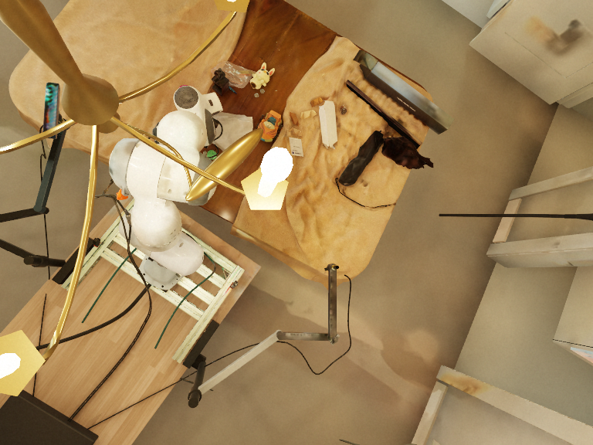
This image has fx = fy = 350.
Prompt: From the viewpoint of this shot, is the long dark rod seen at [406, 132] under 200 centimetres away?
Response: yes

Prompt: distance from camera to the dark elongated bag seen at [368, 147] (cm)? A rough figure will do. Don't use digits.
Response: one hundred fifty centimetres

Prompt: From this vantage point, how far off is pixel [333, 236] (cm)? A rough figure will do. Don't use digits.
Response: one hundred forty-seven centimetres

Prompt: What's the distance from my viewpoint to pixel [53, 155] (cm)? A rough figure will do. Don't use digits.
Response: one hundred fifteen centimetres

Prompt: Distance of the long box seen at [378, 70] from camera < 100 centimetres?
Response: no

